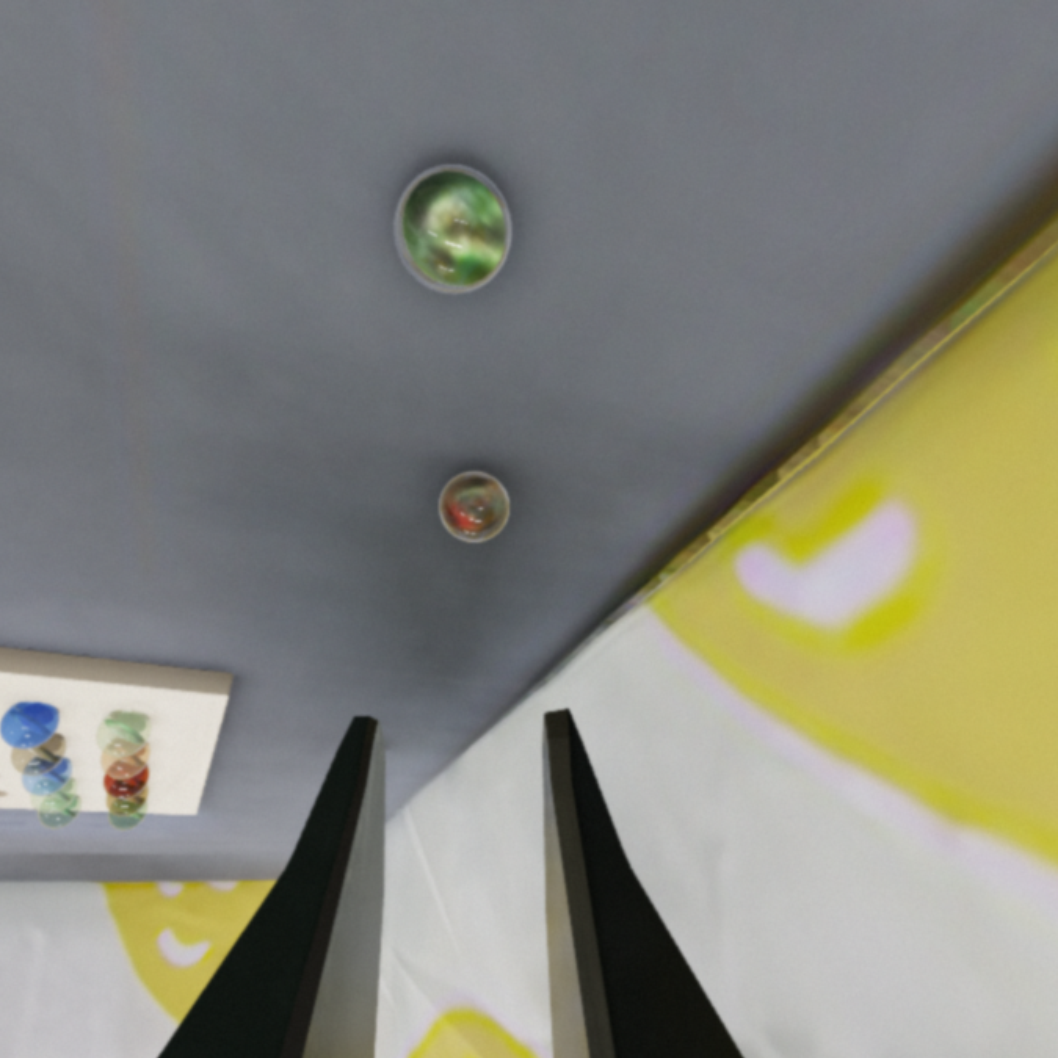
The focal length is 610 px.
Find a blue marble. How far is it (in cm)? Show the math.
Pixel: (24, 717)
Endpoints: (29, 702), (29, 748)
Span in the image = 748 - 702 = 46 px
Actual span ≈ 1.3 cm
Distance from the camera = focal length · actual span / span in the image = 610 · 1.3 / 46 = 17.2 cm
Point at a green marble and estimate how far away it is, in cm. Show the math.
Pixel: (461, 207)
Endpoints: (393, 229), (510, 229)
Span in the image = 510 - 393 = 117 px
Actual span ≈ 1.4 cm
Distance from the camera = focal length · actual span / span in the image = 610 · 1.4 / 117 = 7.3 cm
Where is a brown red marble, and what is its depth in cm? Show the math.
Pixel: (472, 510)
Endpoints: (438, 507), (509, 507)
Span in the image = 509 - 438 = 71 px
Actual span ≈ 1.3 cm
Distance from the camera = focal length · actual span / span in the image = 610 · 1.3 / 71 = 11.2 cm
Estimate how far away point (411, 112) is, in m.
0.071
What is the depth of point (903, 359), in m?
0.104
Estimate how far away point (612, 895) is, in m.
0.082
